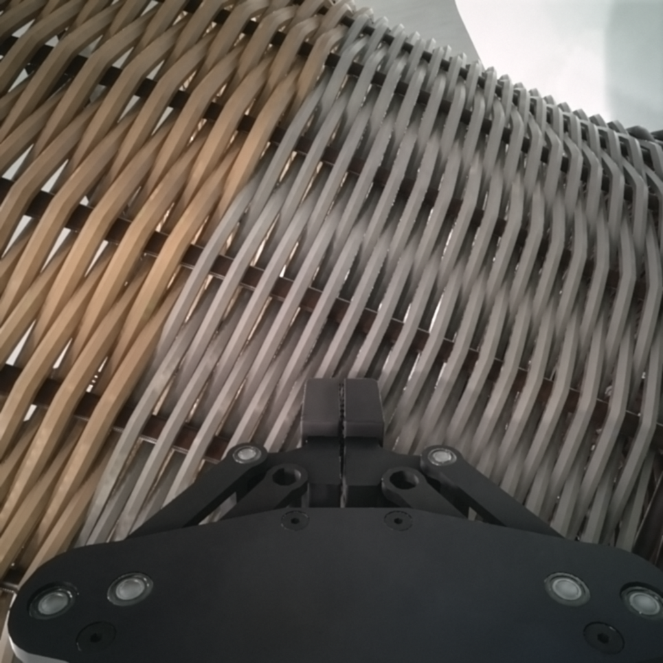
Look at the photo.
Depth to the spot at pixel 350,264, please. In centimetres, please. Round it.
17 cm, roughly.
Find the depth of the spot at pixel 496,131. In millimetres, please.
200 mm.
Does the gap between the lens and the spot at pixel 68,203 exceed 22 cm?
No
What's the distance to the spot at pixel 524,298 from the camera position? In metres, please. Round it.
About 0.17 m.
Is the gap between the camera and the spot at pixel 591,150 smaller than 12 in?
Yes
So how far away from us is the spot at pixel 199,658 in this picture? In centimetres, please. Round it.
Its depth is about 8 cm.
